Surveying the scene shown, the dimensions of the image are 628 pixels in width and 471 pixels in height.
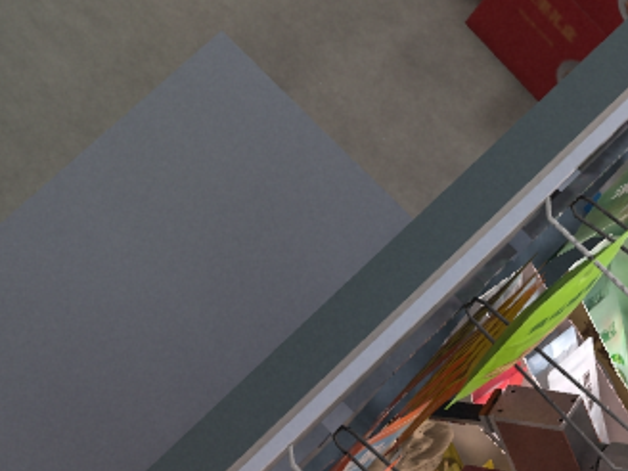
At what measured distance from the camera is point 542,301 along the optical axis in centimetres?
387.6

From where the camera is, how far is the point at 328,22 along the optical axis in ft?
19.209

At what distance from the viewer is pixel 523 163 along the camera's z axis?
3.702m

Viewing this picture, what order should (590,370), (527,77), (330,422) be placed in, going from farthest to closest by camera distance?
(527,77), (590,370), (330,422)

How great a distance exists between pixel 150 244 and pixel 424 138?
63.29 inches

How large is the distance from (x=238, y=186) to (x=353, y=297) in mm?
731

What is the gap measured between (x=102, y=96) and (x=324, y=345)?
85.03 inches

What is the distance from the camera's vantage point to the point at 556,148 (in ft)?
12.203

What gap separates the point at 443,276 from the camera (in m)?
3.774

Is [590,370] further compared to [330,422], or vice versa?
[590,370]

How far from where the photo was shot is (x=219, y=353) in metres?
4.228

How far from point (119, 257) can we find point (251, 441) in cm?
75.2

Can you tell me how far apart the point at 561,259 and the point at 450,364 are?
22.23 inches

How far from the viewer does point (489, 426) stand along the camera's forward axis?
4404mm

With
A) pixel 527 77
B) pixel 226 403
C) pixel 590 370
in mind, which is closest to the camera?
pixel 226 403

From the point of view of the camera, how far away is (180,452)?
348.4 centimetres

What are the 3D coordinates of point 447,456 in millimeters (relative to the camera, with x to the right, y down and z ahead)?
(134, 222, 4588)

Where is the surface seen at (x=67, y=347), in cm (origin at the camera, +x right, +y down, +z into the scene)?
(-22.5, 10.3, 417.7)

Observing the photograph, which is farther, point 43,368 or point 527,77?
point 527,77

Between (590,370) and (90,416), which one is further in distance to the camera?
(590,370)

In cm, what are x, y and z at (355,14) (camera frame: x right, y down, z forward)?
(5.3, -28.5, 587.4)

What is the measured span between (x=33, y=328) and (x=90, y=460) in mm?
136

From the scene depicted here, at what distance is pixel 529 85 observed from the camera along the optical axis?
5.904 meters
